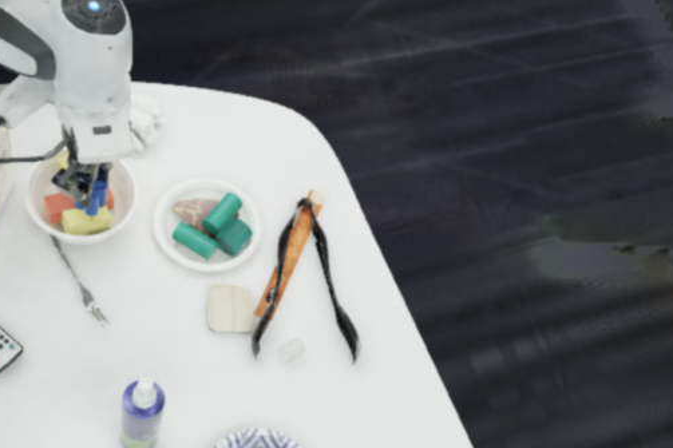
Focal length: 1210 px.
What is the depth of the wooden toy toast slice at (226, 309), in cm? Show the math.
True size ≈ 6.4 cm
Endpoints: (206, 309), (252, 309)
Apparent size = 252 - 206 = 46 px
Depth = focal length * true size / apparent size = 1210 * 6.4 / 46 = 168.3 cm
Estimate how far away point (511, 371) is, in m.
2.606
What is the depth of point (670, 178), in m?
2.938
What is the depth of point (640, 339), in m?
2.716
